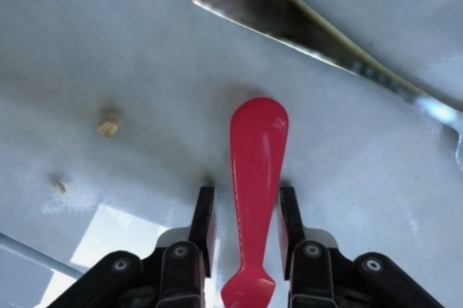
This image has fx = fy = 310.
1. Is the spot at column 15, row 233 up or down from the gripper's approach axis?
You'd move down.
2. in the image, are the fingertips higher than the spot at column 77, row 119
No.
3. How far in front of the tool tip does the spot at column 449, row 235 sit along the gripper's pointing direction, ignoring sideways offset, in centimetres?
Around 0.7 centimetres to go.
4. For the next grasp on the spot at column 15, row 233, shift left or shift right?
From what I can see, left.
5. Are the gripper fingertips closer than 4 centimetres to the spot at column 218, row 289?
no
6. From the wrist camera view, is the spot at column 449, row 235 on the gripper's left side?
no
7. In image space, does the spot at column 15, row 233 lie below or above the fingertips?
The spot at column 15, row 233 appears below the fingertips in the camera image.
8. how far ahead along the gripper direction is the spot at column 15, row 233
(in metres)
Something like 0.013 metres.
